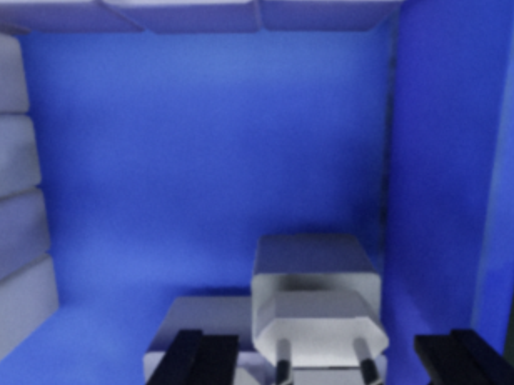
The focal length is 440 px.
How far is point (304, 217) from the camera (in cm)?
16.3
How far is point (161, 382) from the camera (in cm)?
7.1
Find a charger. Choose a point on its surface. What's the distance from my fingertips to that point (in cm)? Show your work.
Where the fingertips would meet: at (325, 380), depth ≈ 9.1 cm
Charger: at (324, 290), depth ≈ 12.5 cm
Ahead = object depth - fingertip depth = 12.5 - 9.1 = 3.4 cm
Right of the fingertips ≈ 0.4 cm
Down from the fingertips ≈ -1.5 cm
Total distance = √(ahead² + right² + down²) = √(3.4² + 0.4² + (-1.5)²) = 3.7 cm
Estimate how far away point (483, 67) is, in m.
0.094
